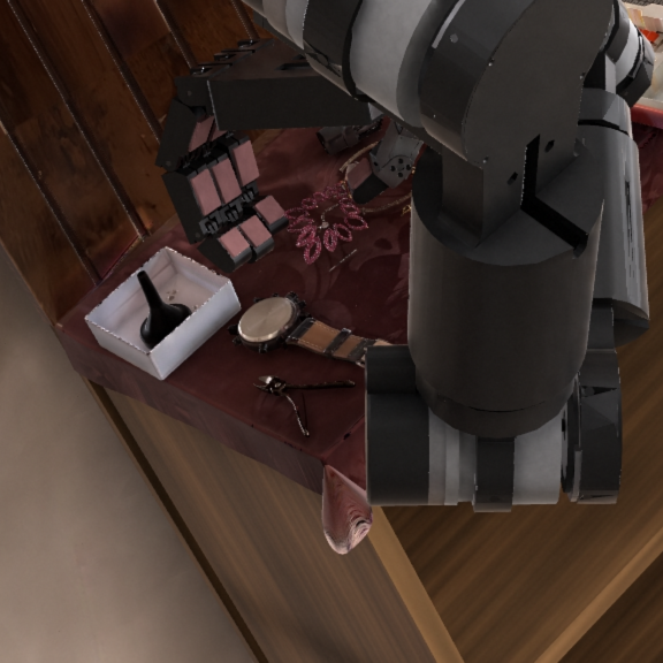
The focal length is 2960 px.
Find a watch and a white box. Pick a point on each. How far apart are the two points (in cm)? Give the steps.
Watch: pixel (257, 325), depth ~ 218.7 cm
White box: pixel (178, 274), depth ~ 229.0 cm
Gap in the image plane ~ 7.4 cm
Depth gap = 229.0 - 218.7 = 10.3 cm
Distance = sqrt(gap in the image plane**2 + depth gap**2) = sqrt(7.4**2 + 10.3**2) = 12.7 cm
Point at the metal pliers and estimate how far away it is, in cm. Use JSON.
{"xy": [272, 387], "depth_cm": 214.3}
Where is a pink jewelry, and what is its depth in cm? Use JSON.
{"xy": [309, 260], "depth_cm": 221.2}
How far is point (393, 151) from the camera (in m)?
2.199
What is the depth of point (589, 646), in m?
2.768
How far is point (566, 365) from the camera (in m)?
1.721
